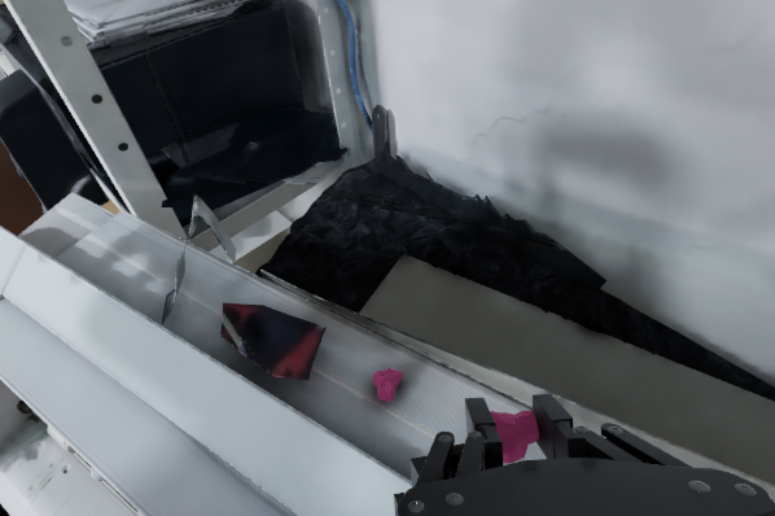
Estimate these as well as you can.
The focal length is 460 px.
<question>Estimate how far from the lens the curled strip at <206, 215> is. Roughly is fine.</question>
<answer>In camera coordinates, the curled strip at <206, 215> has a depth of 27 centimetres.</answer>
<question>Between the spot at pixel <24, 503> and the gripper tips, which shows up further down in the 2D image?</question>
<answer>In the 2D image, the spot at pixel <24, 503> appears further down.</answer>
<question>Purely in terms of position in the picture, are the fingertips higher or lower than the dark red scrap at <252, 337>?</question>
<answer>The fingertips are lower in the picture.</answer>
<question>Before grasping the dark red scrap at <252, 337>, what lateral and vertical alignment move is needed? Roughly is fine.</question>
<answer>To aim the arm at the dark red scrap at <252, 337>, jog it 12 centimetres to the left and 1 centimetre up.</answer>
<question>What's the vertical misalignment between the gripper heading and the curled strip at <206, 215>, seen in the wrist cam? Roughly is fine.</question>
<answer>To bring the jaws onto the curled strip at <206, 215> vertically in the wrist view, the gripper should travel 8 centimetres up.</answer>
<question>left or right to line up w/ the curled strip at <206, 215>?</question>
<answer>Measured against the claw, the curled strip at <206, 215> lies left.</answer>
